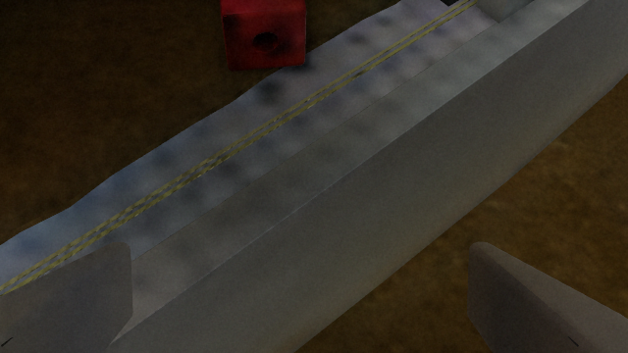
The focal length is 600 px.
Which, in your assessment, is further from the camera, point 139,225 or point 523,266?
point 139,225

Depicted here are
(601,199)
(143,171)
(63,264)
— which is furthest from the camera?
(601,199)

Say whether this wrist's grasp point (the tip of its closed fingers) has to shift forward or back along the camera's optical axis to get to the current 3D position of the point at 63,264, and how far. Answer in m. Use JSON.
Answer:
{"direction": "forward", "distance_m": 0.078}

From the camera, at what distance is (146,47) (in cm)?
27.2

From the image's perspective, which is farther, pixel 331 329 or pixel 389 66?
pixel 331 329

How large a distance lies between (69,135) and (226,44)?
0.07 meters

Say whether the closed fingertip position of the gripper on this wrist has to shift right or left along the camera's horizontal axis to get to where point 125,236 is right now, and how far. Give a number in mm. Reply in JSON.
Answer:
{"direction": "left", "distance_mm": 67}

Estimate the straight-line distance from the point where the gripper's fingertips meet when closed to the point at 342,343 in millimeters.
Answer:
323

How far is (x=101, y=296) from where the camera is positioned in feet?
0.39

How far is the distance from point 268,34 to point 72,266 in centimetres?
16.5

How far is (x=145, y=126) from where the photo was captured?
9.78 inches

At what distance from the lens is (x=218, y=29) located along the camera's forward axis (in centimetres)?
27.9

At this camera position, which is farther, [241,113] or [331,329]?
[331,329]

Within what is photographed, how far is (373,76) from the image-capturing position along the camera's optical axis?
26.9 centimetres

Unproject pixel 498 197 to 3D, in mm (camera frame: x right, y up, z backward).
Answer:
(158, -18, -512)

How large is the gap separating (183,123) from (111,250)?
128 mm

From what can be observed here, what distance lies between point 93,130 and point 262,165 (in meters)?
0.07

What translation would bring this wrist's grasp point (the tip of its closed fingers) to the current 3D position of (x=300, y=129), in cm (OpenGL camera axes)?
(-0.2, 4.3, -11.3)

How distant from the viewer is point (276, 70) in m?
0.27

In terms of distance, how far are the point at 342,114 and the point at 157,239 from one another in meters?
0.09

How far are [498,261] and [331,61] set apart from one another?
171 millimetres

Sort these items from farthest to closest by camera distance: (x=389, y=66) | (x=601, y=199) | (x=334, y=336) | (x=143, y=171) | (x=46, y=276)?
(x=601, y=199) → (x=334, y=336) → (x=389, y=66) → (x=143, y=171) → (x=46, y=276)

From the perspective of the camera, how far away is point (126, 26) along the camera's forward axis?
0.913 feet

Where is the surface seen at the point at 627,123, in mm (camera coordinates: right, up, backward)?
(290, 49, -556)

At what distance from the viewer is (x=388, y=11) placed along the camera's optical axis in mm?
292

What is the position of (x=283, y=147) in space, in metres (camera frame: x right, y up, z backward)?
(-0.013, 0.012, -0.247)

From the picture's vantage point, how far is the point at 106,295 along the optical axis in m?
0.12
